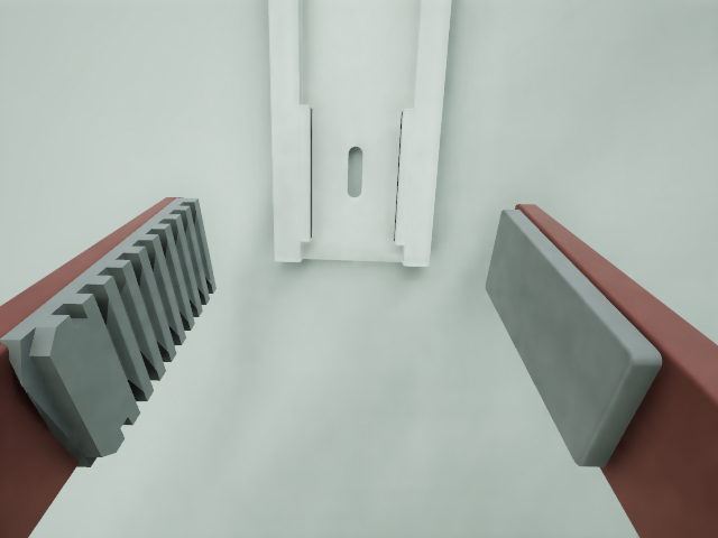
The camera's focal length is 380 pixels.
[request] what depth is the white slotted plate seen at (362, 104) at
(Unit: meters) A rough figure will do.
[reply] 0.09m
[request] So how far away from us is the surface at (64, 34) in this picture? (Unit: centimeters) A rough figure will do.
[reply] 9cm
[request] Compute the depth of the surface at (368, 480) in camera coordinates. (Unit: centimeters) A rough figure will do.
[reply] 13cm
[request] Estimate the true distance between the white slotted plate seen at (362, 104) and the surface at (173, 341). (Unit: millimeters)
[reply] 68mm
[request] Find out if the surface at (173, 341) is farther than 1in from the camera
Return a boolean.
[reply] true
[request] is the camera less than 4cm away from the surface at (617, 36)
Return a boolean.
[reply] false
